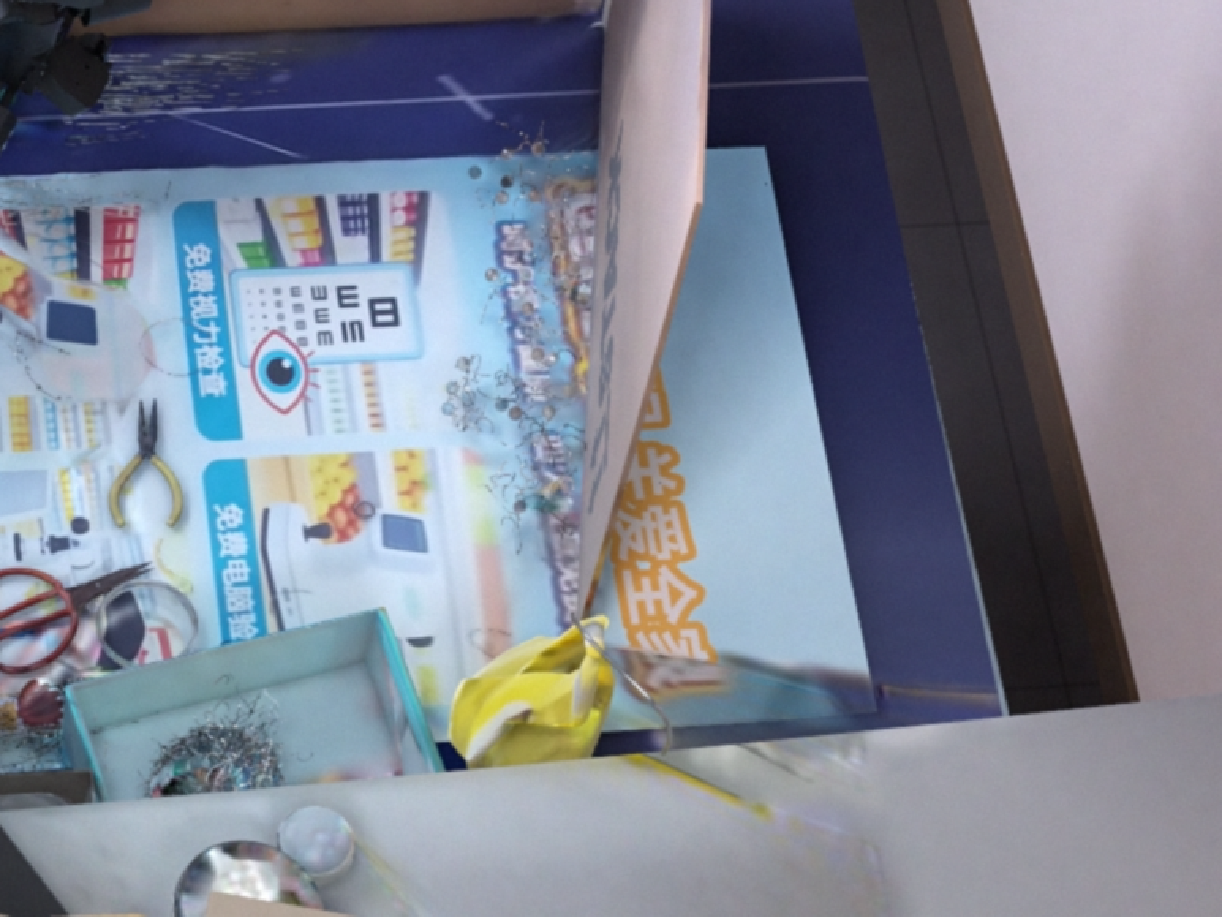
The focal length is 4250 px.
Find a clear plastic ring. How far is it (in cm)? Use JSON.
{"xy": [122, 623], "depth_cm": 362.9}
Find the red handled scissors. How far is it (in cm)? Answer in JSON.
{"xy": [87, 590], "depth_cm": 363.9}
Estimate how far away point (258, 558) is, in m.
3.68
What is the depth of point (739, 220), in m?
3.93
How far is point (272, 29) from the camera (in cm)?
398.5
